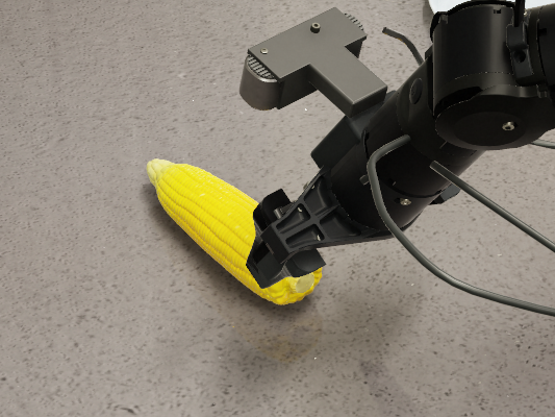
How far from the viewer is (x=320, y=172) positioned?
4.038 ft

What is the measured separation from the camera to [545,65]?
3.553ft

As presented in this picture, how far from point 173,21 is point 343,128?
17.90 inches

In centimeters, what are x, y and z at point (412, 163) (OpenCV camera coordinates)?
(7.2, -2.4, 116.0)

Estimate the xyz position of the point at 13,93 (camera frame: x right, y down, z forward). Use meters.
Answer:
(-0.190, -0.082, 1.563)

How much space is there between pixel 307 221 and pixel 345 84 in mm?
79

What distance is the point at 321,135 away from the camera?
1511mm

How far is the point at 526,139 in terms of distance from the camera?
1120 millimetres

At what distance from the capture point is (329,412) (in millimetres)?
1283

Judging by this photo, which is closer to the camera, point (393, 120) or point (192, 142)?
point (393, 120)

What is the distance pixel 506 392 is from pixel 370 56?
1.230 ft

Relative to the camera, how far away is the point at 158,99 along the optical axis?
1.552 meters

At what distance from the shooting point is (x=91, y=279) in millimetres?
1389

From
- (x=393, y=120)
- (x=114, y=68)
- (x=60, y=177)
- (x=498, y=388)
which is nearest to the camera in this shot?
(x=393, y=120)

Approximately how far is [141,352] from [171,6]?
0.401m

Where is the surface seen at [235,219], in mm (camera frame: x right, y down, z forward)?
(-26, 7, 1365)

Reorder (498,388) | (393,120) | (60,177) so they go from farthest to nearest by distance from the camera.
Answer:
(60,177) > (498,388) > (393,120)

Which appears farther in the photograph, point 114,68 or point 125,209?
point 114,68

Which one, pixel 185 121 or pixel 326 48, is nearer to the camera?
pixel 326 48

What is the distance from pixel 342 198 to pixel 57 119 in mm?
373

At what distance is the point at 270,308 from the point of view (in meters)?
1.362

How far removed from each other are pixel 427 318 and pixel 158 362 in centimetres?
16.9

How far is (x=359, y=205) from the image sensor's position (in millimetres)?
1212
